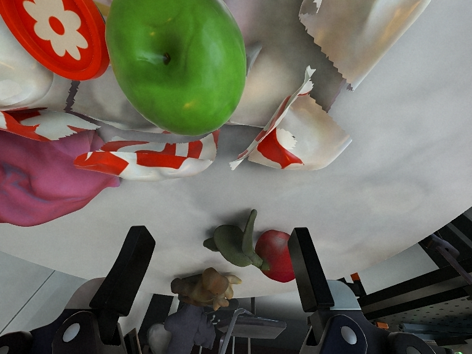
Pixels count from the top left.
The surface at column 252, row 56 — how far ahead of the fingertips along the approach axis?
8.9 cm
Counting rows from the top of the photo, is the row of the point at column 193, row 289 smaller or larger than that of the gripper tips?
larger
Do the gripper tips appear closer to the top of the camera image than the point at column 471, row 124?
no
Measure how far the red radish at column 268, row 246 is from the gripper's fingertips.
17.4 cm
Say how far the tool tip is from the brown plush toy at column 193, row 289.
37.5 cm
